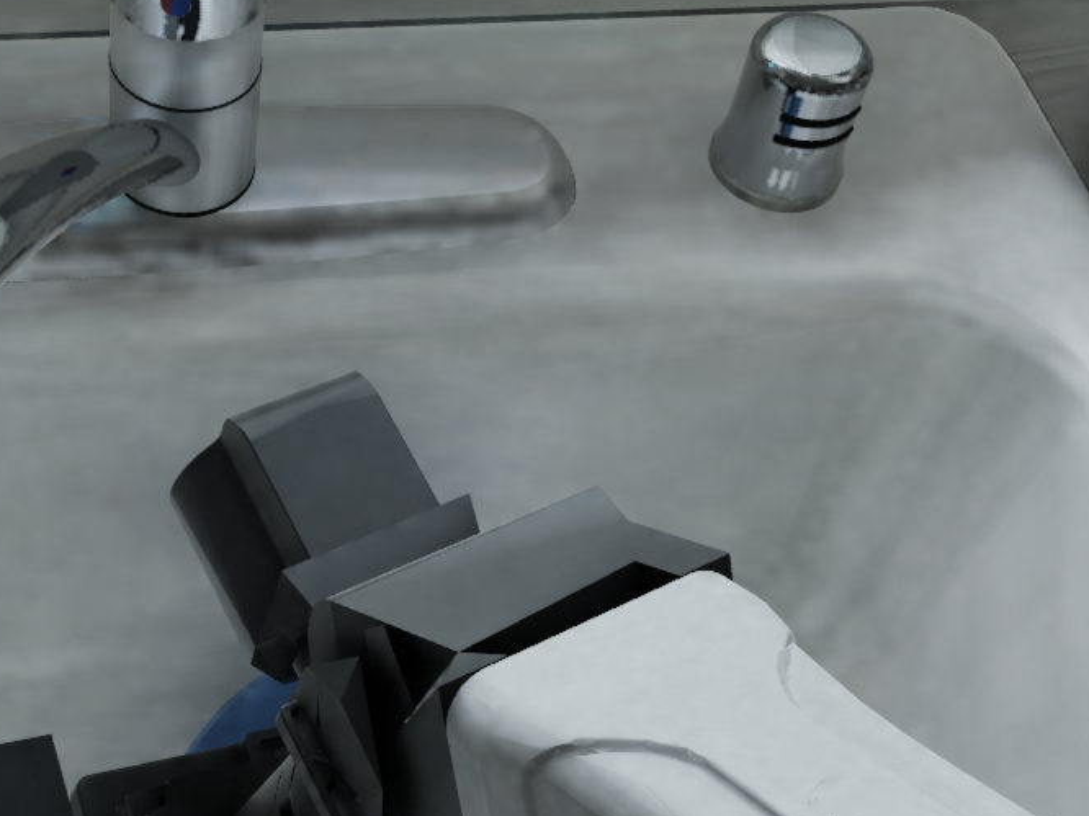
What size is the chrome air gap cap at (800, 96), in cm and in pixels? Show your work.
Real size ≈ 6.6 cm
Endpoints: (757, 207), (832, 18)
Size in pixels = √((832 − 757)² + (207 − 18)²) = 203 px
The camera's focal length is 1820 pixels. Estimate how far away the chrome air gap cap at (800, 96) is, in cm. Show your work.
Depth = focal length × real size / size in pixels = 1820 × 6.6 / 203 = 59.2 cm
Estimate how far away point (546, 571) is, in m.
0.365
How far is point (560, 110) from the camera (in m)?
0.629
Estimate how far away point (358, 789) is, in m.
0.365
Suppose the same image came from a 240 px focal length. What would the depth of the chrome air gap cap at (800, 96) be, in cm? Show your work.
Depth = focal length × real size / size in pixels = 240 × 6.6 / 203 = 7.8 cm
